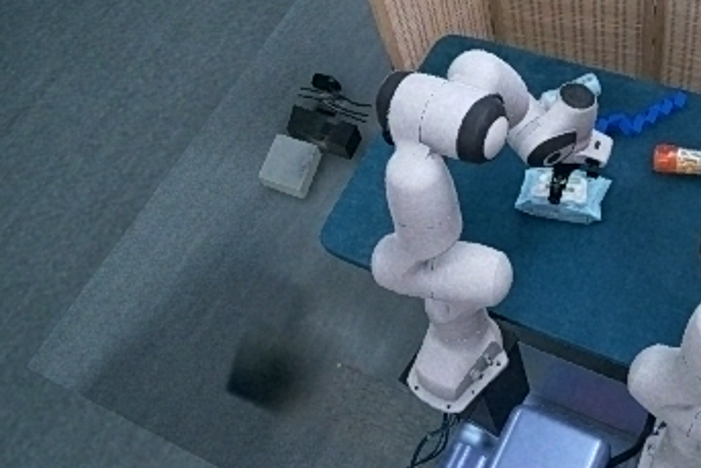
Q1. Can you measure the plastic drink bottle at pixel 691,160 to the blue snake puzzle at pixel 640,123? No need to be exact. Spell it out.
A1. Seventeen centimetres.

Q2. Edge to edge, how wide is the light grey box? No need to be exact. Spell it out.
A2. Eighteen centimetres.

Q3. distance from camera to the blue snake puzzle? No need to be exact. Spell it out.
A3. Two hundred three centimetres.

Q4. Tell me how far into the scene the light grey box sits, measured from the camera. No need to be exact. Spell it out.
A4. Three hundred six centimetres.

